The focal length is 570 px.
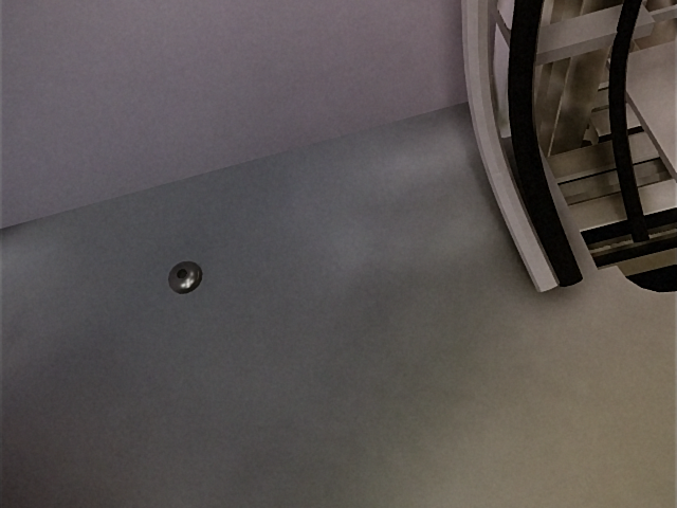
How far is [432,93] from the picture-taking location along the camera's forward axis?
0.183m

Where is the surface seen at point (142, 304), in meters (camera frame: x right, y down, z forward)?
(-0.061, 0.015, 0.175)

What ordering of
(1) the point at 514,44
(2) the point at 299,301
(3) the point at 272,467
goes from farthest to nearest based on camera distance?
(2) the point at 299,301 > (3) the point at 272,467 > (1) the point at 514,44

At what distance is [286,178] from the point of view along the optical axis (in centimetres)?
18.8

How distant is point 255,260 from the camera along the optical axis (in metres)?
0.175

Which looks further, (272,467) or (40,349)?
(40,349)

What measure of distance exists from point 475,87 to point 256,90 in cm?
6.7

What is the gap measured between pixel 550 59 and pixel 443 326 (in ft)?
0.240

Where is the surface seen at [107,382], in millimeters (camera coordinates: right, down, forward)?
(-67, 37, 164)

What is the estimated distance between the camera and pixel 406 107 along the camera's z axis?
18.6 cm

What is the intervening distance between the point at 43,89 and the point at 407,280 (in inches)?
4.45

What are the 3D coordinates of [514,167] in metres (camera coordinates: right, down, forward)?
(0.054, -0.026, 0.174)

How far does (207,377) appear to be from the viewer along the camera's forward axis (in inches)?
6.28

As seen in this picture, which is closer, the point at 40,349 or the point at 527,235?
the point at 527,235

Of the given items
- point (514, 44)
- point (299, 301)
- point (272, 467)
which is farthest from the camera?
point (299, 301)

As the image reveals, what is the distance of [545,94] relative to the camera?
0.588 ft

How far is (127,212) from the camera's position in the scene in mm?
193

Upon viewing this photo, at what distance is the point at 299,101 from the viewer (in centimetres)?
17.5

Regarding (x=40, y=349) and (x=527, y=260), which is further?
(x=40, y=349)

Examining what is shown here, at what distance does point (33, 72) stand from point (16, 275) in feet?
0.241

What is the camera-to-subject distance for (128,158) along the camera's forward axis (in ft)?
0.598

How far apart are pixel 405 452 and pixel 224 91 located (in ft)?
0.367
